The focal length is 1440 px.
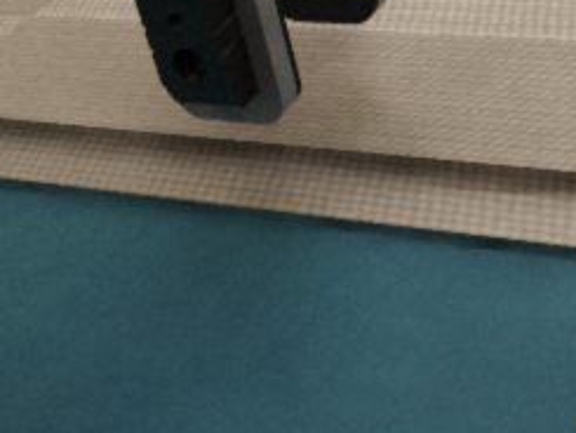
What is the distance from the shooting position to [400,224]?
0.801ft

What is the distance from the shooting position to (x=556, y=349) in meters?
0.212

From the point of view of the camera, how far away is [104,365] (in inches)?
9.18

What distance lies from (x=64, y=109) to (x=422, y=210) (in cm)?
9.0

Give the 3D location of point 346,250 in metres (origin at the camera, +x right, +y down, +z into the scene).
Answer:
(0.010, 0.006, 0.245)

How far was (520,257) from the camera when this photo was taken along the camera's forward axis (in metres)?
0.233

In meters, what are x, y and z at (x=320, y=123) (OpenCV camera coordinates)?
(0.006, -0.017, 0.272)

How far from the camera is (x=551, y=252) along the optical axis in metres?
0.232

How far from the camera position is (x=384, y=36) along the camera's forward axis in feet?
0.983

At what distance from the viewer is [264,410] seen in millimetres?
215

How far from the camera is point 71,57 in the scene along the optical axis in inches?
12.79

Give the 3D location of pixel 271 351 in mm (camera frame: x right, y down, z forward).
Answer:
(-3, 21, 227)

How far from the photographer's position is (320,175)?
263 millimetres
